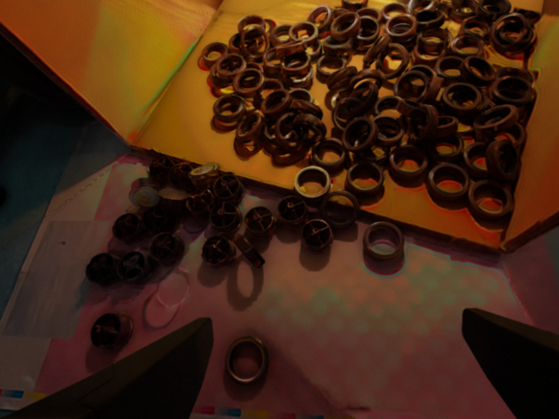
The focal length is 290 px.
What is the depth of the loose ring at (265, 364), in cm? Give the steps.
True span ≈ 3.3 cm
Edge pixels: (225, 360), (269, 360)
Span in pixels = 269 - 225 = 44 px
Depth = focal length · true span / span in pixels = 290 · 3.3 / 44 = 21.8 cm
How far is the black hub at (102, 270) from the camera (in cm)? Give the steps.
True span ≈ 2.9 cm
Edge pixels: (102, 285), (104, 253)
Span in pixels = √((104 - 102)² + (285 - 253)²) = 32 px
Depth = focal length · true span / span in pixels = 290 · 2.9 / 32 = 26.3 cm
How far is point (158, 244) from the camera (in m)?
0.251
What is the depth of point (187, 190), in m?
0.291
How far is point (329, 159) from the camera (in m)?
0.280
